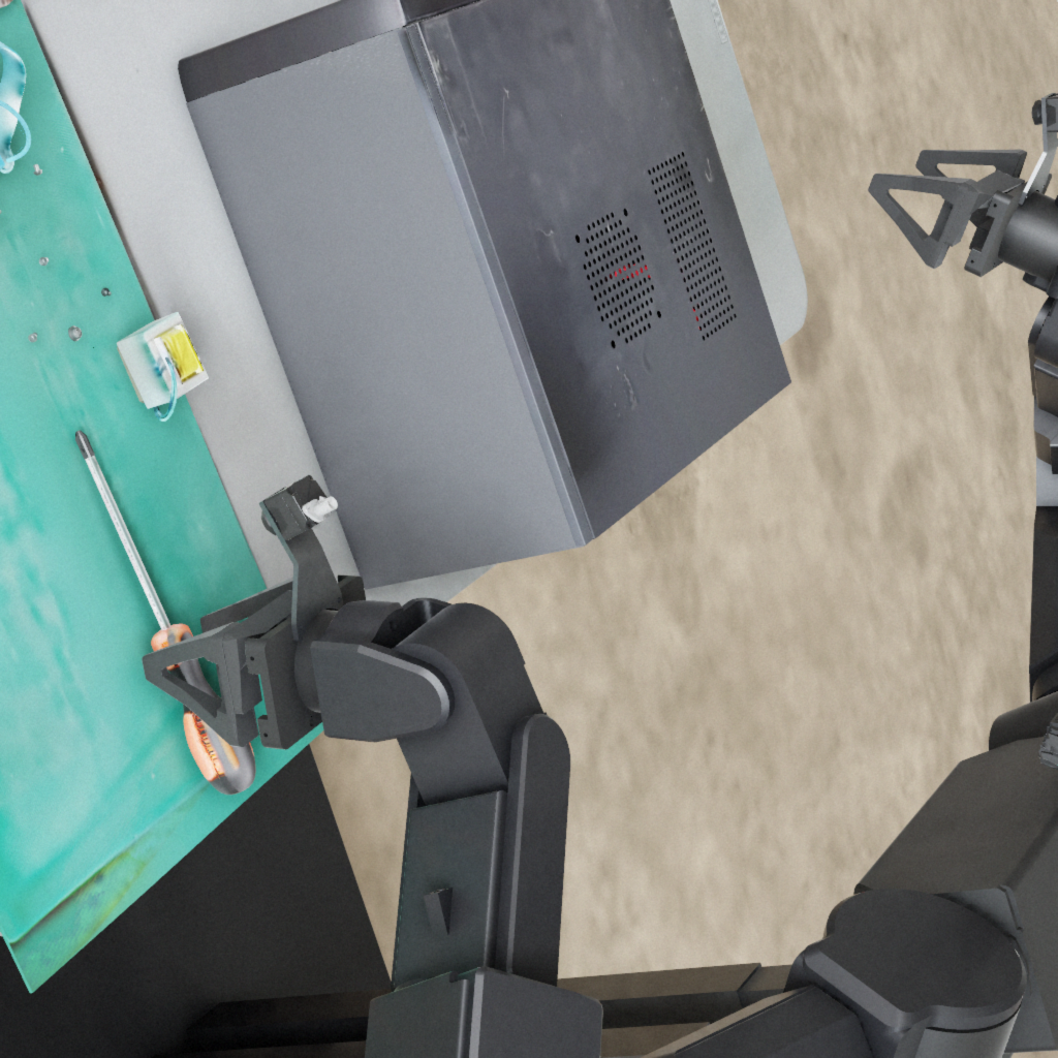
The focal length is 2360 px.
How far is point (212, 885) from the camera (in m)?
2.069
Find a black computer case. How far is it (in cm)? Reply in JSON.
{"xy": [542, 364], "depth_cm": 143.7}
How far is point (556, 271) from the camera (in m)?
1.470
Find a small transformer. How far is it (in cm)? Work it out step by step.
Position in the image: (166, 355)
Endpoints: (144, 326), (178, 397)
Apparent size = √((178 − 144)² + (397 − 326)²) = 79 px
Real size ≈ 4.6 cm
Distance = focal length × real size / apparent size = 2360 × 4.6 / 79 = 137.4 cm
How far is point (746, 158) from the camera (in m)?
2.125
